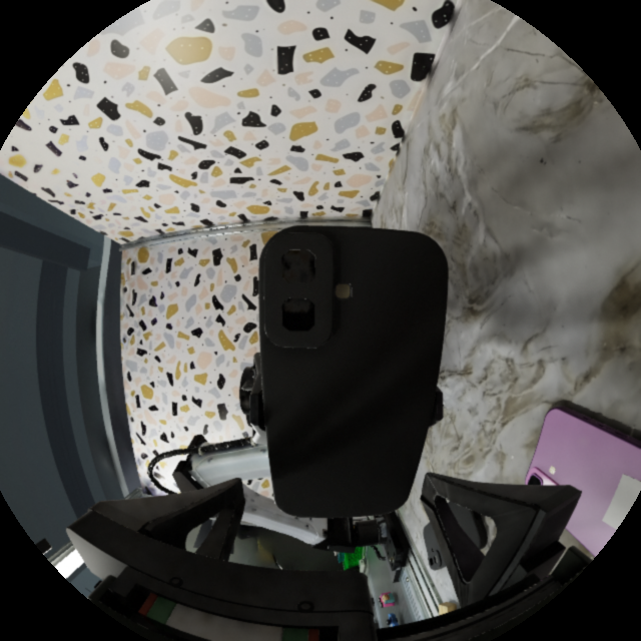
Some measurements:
[INFO] camera range to the spot at pixel (290, 241): 3.4 inches
[INFO] depth to the phone at (303, 265): 3.5 inches
[INFO] the spot at pixel (492, 159) range from camera: 6.0 inches
